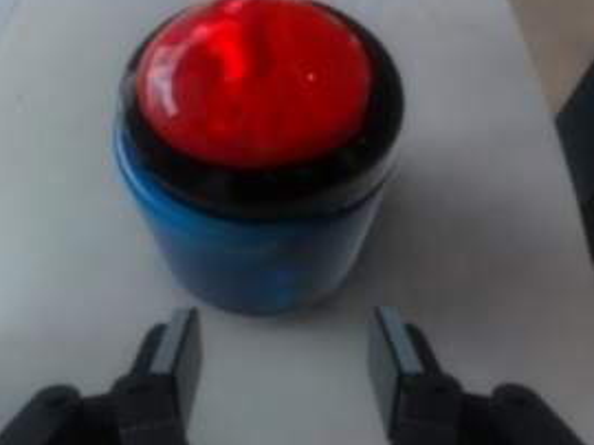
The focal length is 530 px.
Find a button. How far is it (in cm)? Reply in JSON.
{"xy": [315, 120], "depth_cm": 15.1}
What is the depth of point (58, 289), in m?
0.252
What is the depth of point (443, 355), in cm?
24.1
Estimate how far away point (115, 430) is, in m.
0.111
